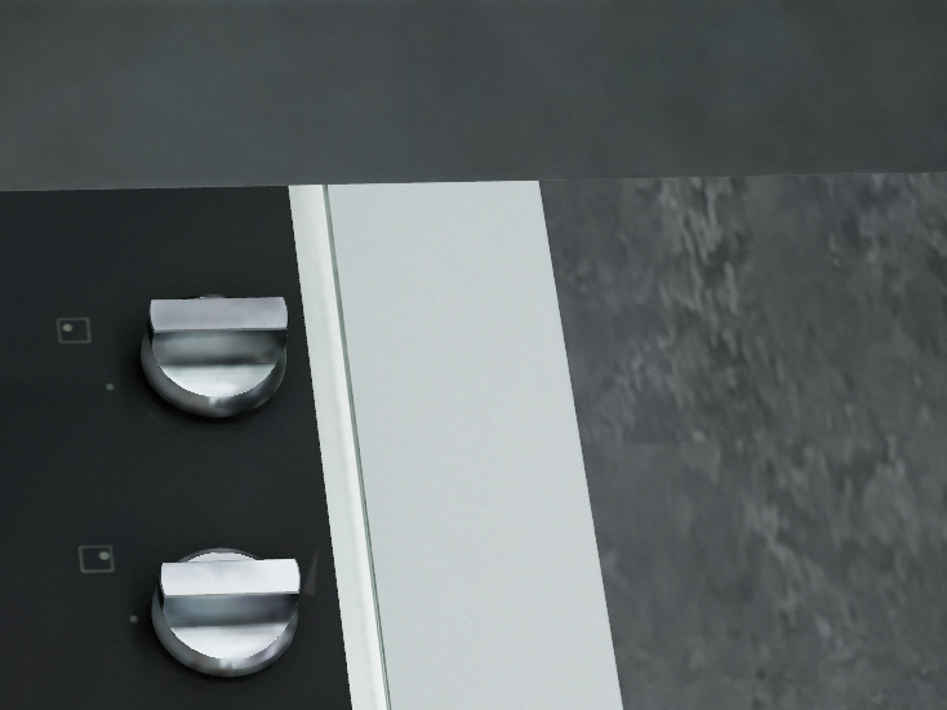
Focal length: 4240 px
Is the hob knob at (217, 608) small enough across to fit a 30 mm opening?
No
What is the distance between the camera and the hob knob at (217, 608)?
Around 1176 mm
